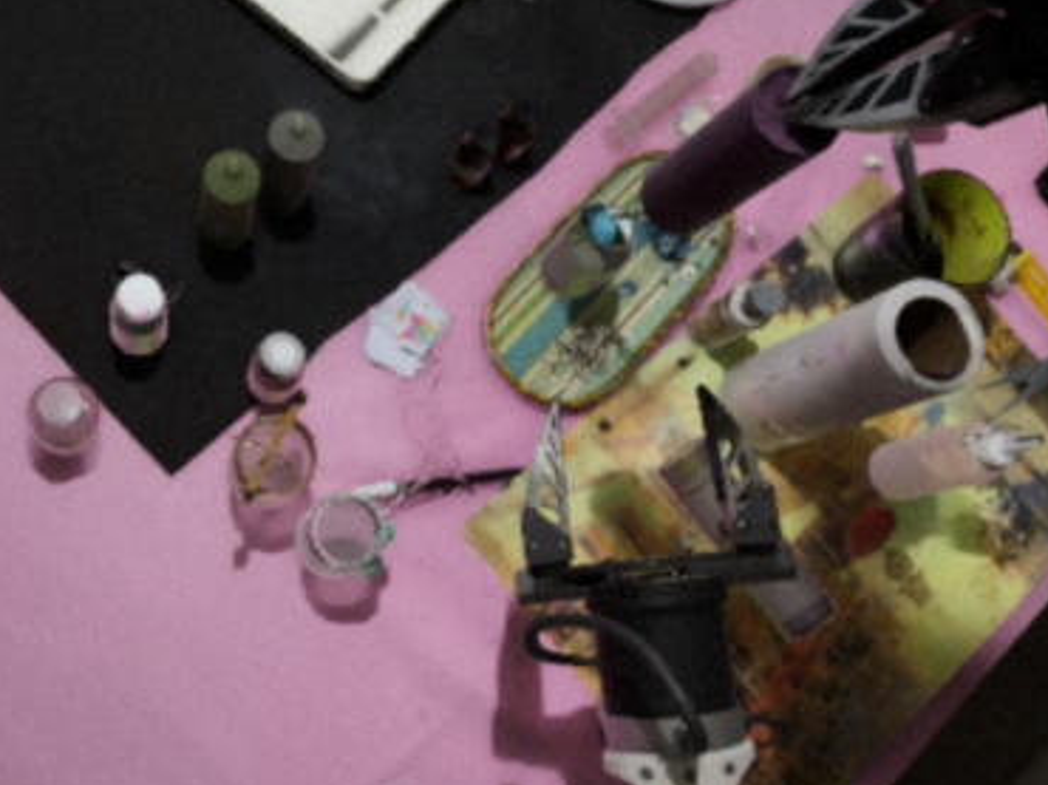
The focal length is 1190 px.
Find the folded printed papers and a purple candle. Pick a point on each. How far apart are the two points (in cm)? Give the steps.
Folded printed papers: at (400, 344), depth ≈ 86.0 cm
Purple candle: at (735, 154), depth ≈ 49.7 cm
Offset across the image ≈ 14.6 cm
Depth offset = 86.0 - 49.7 = 36.3 cm
Straight-line distance = sqrt(offset across the image^2 + depth offset^2) = sqrt(14.6^2 + 36.3^2) = 39.1 cm
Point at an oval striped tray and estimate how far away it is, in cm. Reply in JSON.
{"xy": [516, 298], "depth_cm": 88.4}
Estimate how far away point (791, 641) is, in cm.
86.3
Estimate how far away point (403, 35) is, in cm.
92.4
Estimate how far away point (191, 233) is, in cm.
86.0
